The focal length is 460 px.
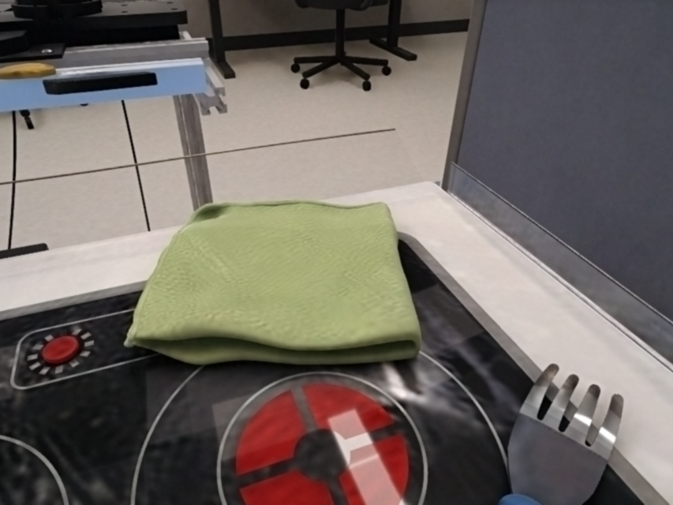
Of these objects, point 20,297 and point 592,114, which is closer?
point 20,297

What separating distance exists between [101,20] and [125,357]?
0.318 meters

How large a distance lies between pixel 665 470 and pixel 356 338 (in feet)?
0.323

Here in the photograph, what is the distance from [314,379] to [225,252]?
0.234ft

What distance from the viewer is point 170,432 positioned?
0.141 metres

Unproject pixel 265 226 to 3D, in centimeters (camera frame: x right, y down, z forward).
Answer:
(-3.3, -1.2, 21.2)

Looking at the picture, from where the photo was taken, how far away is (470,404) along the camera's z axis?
5.99 inches

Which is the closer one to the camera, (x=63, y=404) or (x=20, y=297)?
(x=63, y=404)

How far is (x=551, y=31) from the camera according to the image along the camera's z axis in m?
0.324

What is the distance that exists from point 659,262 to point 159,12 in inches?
16.02

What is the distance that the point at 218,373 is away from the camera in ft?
0.523

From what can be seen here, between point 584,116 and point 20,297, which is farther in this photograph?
point 584,116

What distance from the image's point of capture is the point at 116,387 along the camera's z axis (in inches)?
6.04

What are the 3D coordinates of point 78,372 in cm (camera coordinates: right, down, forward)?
(-9.0, 4.2, 15.8)

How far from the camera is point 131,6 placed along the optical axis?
400 millimetres

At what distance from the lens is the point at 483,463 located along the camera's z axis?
0.446 feet

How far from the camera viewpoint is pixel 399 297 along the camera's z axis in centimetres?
17.0
